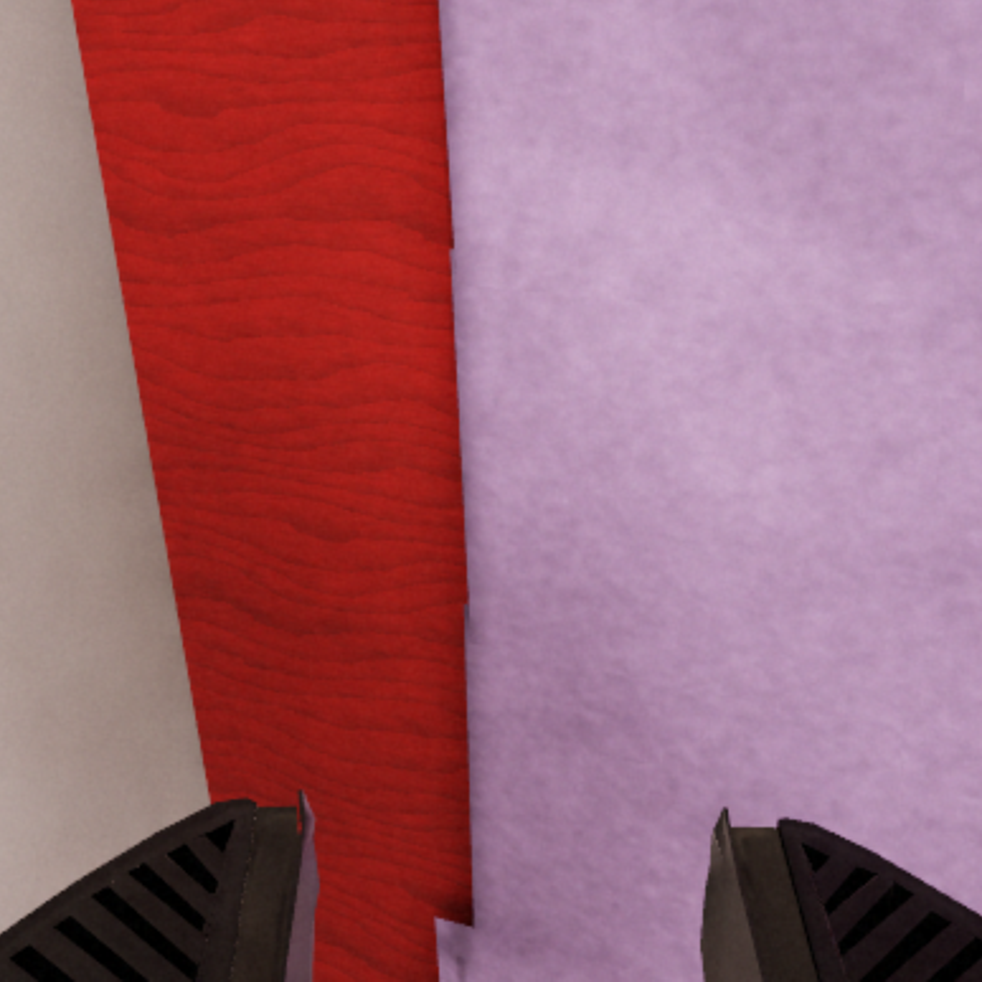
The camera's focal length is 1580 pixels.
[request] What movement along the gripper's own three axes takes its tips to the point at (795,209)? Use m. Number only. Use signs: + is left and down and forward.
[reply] -0.045, -0.030, 0.110
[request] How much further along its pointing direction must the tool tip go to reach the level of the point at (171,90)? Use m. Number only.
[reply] 0.168
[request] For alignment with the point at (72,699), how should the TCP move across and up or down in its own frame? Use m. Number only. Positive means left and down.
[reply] 0.104, 0.143
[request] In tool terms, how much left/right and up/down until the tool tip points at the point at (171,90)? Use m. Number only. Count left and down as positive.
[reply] 0.054, -0.033
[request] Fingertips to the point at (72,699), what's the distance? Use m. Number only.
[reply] 0.290
